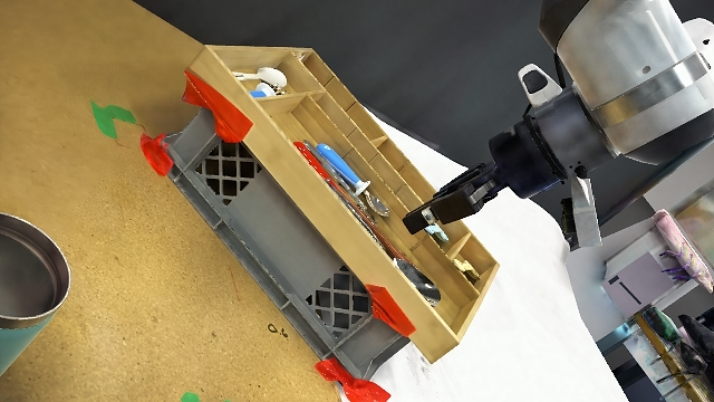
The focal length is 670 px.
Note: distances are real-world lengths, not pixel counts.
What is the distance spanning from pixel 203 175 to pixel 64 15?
30.8cm

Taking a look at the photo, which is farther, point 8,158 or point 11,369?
point 8,158

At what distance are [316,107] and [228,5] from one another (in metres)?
0.369

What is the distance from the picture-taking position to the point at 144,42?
101.0 centimetres

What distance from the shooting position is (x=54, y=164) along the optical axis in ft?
2.289

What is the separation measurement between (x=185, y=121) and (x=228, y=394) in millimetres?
433

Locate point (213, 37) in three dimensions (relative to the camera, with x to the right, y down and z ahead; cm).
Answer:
(-25.3, -28.9, 118.3)

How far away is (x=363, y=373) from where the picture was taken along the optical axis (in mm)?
800

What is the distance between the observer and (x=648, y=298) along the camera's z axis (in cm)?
226.5

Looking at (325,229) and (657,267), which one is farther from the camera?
(657,267)

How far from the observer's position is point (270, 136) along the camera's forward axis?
29.99 inches

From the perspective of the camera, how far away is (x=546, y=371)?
126.9 centimetres

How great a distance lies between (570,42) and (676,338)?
191.6 cm

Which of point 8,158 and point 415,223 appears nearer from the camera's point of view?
point 8,158

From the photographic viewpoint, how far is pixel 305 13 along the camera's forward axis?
3.917ft

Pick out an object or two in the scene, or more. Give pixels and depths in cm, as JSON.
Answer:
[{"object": "white utensil", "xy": [262, 73], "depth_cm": 90.8}, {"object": "blue handled utensil", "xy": [333, 161], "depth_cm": 86.8}, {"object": "grey plastic crate", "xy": [270, 249], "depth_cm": 81.6}]

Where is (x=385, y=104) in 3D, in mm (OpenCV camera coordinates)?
(59, -199, 1380)

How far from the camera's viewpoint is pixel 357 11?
1.216 m
